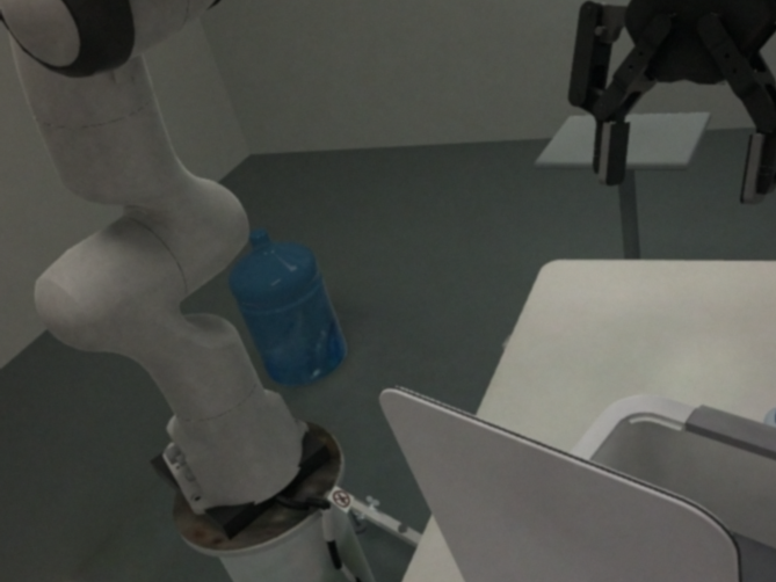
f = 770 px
### Before I pick it up, is the blue water jug at (309, 335) wider than 0.5m? Answer in JSON.
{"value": false}

### Estimate how far the blue water jug at (309, 335) lies from the stand at (672, 139) in the physical scene. (Unit: meters) Answer in JSON.
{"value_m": 1.21}

### Check the length of the blue water jug at (309, 335). (Unit: meters) Answer in JSON.
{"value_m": 0.51}

### The blue water jug at (309, 335) or the levelling bar at (375, 517), which one's closer? Answer in JSON.
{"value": "levelling bar"}

